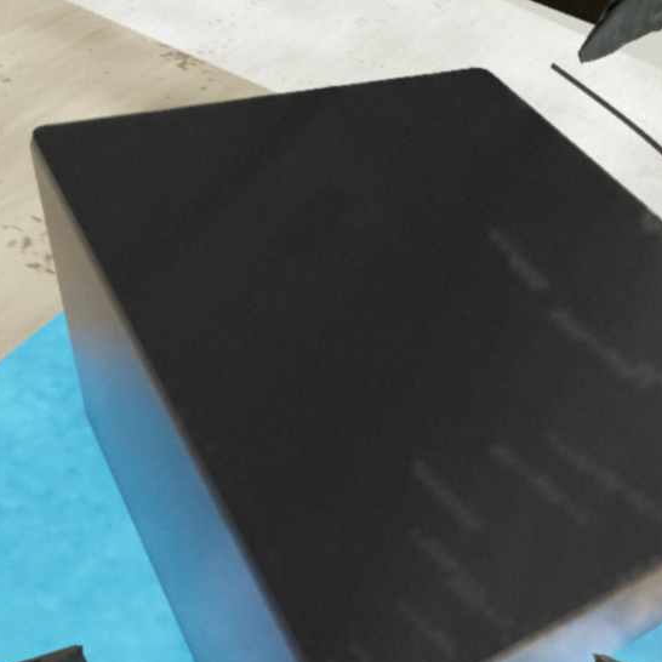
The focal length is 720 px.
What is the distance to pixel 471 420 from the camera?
16.0 centimetres

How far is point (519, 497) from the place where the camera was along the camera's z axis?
14.7 cm

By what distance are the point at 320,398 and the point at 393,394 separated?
17mm

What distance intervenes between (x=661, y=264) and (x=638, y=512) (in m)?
0.09

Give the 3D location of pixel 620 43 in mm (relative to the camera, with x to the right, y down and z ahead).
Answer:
(118, -115, 311)

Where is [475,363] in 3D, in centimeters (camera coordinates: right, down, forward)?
(3.5, 0.8, 17.3)

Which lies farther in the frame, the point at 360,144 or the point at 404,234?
the point at 360,144

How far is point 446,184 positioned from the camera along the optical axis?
0.741 ft

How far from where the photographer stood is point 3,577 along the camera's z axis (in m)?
0.25

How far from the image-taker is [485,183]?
23.0 cm

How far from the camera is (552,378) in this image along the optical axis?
17.3 centimetres

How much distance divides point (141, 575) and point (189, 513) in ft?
0.37

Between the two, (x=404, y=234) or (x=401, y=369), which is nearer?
(x=401, y=369)

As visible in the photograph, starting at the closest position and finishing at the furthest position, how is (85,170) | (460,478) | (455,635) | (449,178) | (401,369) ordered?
(455,635)
(460,478)
(401,369)
(85,170)
(449,178)

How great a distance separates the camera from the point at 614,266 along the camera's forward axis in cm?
20.9

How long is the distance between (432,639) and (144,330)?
93mm

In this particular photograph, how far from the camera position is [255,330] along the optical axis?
0.17 meters
